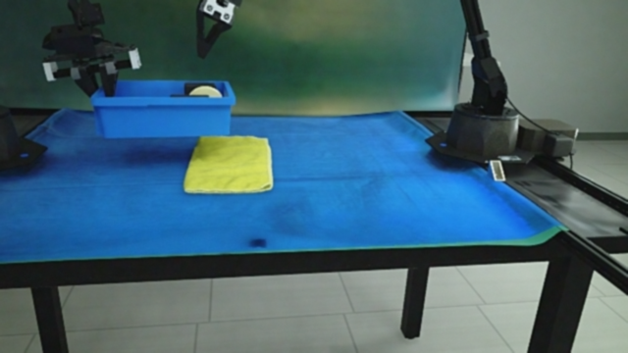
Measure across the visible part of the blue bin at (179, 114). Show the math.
Actual size: about 22.3 cm
Opposite edges: (94, 109), (230, 109)
Apparent size = 230 - 94 = 136 px
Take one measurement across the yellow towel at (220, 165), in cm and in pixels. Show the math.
Actual size: about 14.8 cm
Opposite edges: (188, 165), (270, 165)
Apparent size = 270 - 188 = 82 px
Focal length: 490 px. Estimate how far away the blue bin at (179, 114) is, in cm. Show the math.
Distance = focal length * actual size / apparent size = 490 * 22.3 / 136 = 80.3 cm
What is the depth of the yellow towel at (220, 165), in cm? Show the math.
Distance = focal length * actual size / apparent size = 490 * 14.8 / 82 = 88.4 cm
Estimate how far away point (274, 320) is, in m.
1.656
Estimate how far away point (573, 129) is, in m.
0.968
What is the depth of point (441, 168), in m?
0.953
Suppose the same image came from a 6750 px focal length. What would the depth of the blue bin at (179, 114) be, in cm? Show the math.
Distance = focal length * actual size / apparent size = 6750 * 22.3 / 136 = 1106.8 cm
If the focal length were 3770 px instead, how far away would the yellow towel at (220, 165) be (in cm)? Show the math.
Distance = focal length * actual size / apparent size = 3770 * 14.8 / 82 = 680.4 cm
